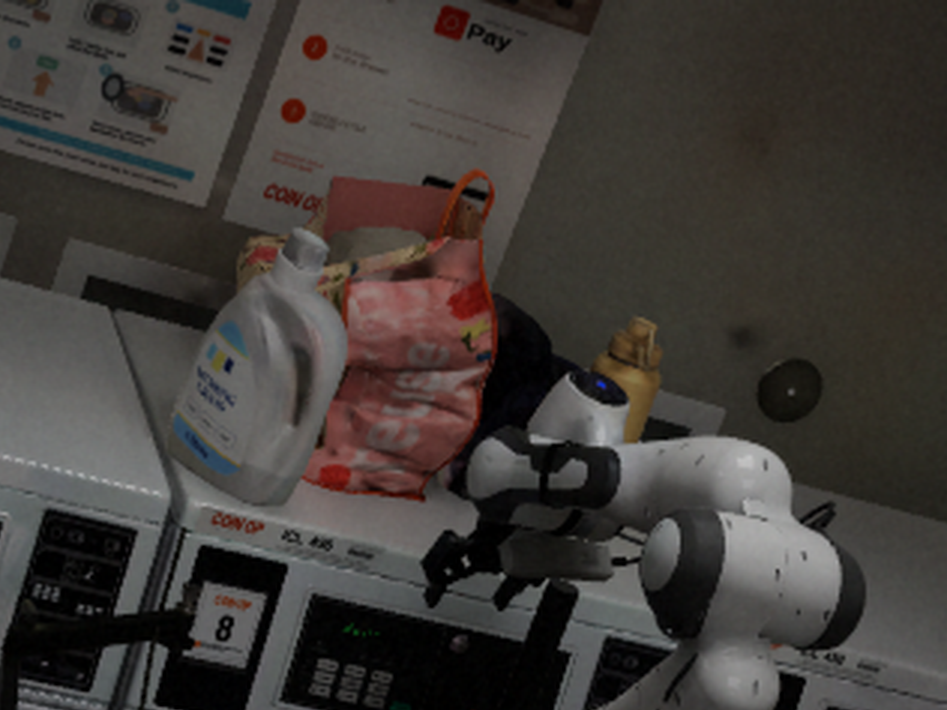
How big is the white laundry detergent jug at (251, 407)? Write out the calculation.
Physical size ≈ 27.2 cm
Edge pixels: (218, 490), (307, 269)
Apparent size = √((307 - 218)² + (490 - 269)²) = 238 px
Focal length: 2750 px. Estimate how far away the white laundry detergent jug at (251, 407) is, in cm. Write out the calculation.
Depth = focal length · physical size / apparent size = 2750 · 27.2 / 238 = 314.3 cm
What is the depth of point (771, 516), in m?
2.551
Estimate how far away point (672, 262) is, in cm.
402.0
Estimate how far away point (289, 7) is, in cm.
371.8
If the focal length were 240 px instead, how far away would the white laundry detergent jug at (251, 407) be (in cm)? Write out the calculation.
Depth = focal length · physical size / apparent size = 240 · 27.2 / 238 = 27.4 cm
